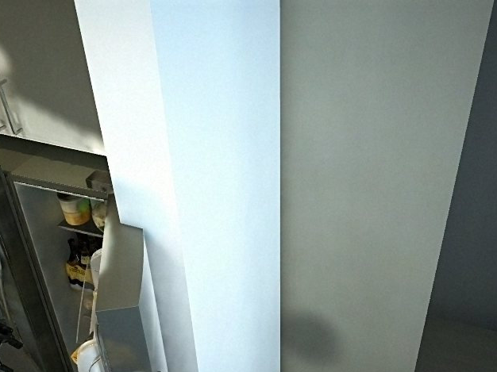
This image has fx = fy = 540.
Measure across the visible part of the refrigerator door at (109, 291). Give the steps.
Real span ≈ 20.0 cm
Edge pixels: (81, 296), (153, 284)
Span in pixels = √((153 - 81)² + (296 - 284)²) = 73 px
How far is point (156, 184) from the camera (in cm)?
136.0
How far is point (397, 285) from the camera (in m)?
2.179
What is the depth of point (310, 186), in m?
2.097
